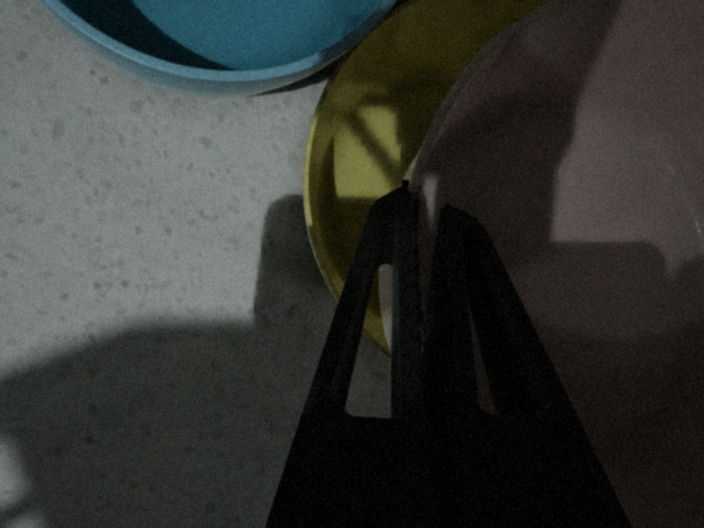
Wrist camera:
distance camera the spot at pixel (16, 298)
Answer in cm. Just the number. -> 20
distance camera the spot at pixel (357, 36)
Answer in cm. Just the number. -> 17
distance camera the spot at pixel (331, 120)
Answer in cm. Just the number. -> 21
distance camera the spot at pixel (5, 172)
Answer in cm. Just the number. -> 20
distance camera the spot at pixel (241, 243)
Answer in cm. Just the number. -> 22
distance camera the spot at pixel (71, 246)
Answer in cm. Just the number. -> 21
